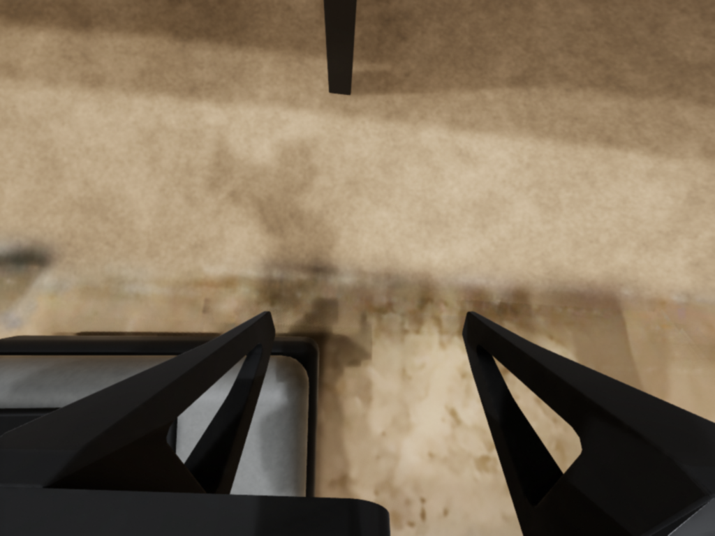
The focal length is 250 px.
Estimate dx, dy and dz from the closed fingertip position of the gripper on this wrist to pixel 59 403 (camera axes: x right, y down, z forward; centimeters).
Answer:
(-32.8, 12.2, 15.1)

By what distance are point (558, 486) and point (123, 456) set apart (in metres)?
0.10

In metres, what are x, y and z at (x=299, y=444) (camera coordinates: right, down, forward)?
(-0.071, 0.215, 0.301)

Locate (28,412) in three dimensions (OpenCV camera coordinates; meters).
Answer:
(-0.344, 0.152, 0.259)

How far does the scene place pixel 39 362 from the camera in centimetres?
29.6

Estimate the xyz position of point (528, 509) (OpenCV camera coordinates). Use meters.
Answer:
(0.051, 0.072, 0.073)

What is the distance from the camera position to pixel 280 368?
30.6 centimetres

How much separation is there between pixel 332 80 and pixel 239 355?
1.794ft

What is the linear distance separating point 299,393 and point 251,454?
7.8cm

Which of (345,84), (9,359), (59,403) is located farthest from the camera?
(345,84)

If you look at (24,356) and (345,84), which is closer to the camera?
(24,356)

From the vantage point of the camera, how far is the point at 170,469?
60 mm

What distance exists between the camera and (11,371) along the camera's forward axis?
28.1 cm

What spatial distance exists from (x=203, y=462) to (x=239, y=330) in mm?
43

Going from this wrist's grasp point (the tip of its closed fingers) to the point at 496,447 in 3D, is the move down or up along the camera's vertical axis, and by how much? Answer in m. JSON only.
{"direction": "down", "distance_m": 0.039}

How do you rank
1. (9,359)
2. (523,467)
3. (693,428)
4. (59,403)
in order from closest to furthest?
(693,428)
(523,467)
(59,403)
(9,359)

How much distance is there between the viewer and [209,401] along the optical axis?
0.28 m

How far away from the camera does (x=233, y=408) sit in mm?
92

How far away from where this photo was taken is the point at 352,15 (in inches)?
13.89

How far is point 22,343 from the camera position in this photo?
1.163 ft

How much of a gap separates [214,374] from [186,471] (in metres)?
0.02

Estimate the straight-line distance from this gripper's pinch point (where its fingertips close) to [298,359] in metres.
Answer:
0.29

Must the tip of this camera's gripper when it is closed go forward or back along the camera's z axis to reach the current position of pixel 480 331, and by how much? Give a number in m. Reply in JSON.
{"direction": "back", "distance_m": 0.019}

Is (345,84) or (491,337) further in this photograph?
(345,84)

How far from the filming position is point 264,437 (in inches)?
11.06

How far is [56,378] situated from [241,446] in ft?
1.17

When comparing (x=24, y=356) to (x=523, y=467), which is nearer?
(x=523, y=467)
